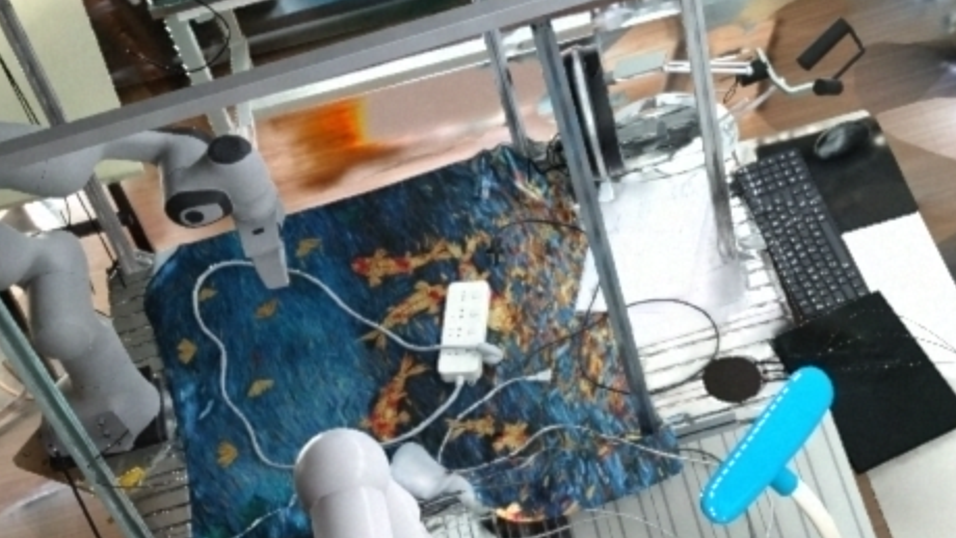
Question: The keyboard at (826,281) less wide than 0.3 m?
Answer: Yes

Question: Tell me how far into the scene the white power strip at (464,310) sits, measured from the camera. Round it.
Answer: About 4.1 m

